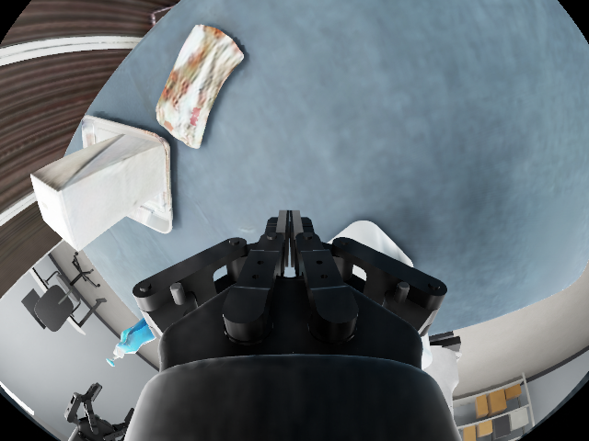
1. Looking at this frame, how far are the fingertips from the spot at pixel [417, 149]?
~19.2 cm
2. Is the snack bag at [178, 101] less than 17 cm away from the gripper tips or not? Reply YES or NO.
NO
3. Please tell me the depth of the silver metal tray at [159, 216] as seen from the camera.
~39.6 cm
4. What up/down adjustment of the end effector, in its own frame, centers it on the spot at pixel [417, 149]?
4.6 cm up
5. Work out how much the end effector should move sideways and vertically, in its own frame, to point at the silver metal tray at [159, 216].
24.6 cm to the left, 8.5 cm down
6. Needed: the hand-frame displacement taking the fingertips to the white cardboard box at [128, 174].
21.7 cm to the left, 2.0 cm up, 12.7 cm forward
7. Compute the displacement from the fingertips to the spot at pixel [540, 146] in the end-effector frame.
33.4 cm to the right, 8.5 cm up, 5.7 cm forward
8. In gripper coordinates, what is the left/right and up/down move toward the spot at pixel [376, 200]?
11.1 cm to the right, 2.6 cm down
